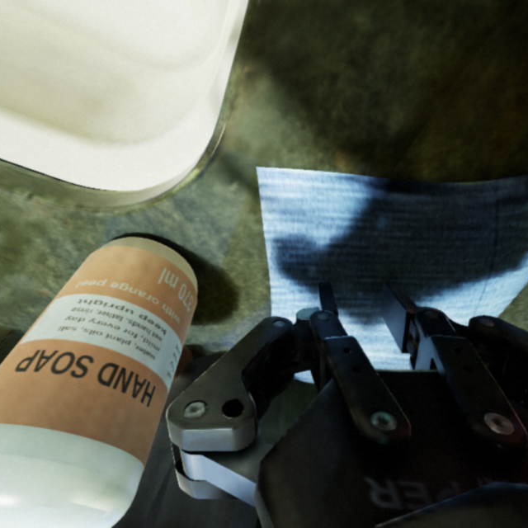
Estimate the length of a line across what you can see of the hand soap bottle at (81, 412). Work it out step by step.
True span ≈ 6.6 cm
Opposite edges: (9, 353), (145, 464)
Apparent span = √((145 - 9)² + (464 - 353)²) = 176 px
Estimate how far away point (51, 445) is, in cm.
9.0
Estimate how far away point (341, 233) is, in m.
0.16
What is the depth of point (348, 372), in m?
0.08
